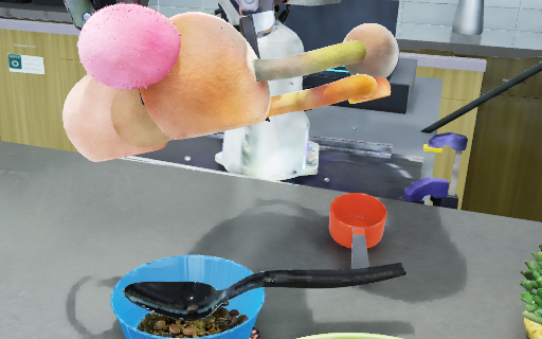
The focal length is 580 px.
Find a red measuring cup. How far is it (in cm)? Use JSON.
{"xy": [355, 216], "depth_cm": 67.4}
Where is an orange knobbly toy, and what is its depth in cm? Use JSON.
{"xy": [201, 58], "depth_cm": 28.2}
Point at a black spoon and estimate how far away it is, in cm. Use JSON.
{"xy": [173, 306], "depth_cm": 47.4}
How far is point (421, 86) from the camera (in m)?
1.774
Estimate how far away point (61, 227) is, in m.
0.655
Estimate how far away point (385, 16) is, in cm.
143.1
